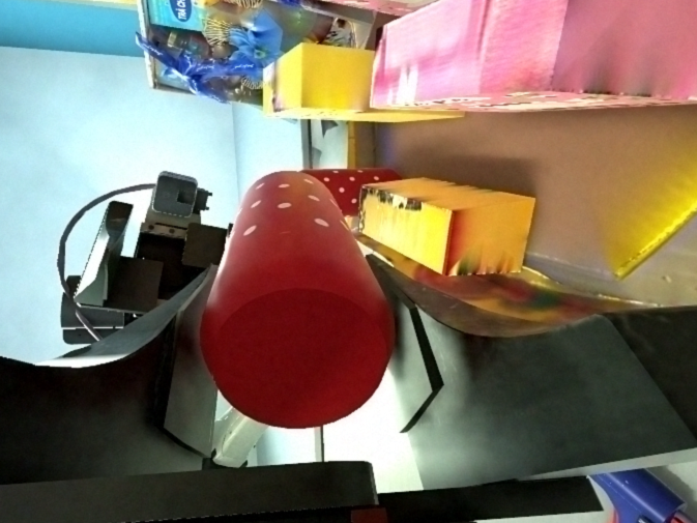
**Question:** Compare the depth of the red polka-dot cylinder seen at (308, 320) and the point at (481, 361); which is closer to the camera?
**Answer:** Closer: the point at (481, 361)

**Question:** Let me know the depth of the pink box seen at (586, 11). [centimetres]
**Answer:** It's roughly 14.3 centimetres from the lens.

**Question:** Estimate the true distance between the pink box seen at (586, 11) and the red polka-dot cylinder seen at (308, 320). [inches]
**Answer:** I get 6.2 inches.

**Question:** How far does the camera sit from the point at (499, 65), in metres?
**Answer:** The depth is 0.149 metres.

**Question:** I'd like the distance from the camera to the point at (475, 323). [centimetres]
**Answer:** Close to 8.0 centimetres.

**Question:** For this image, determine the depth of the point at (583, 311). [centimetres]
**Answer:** Depth: 27.9 centimetres.

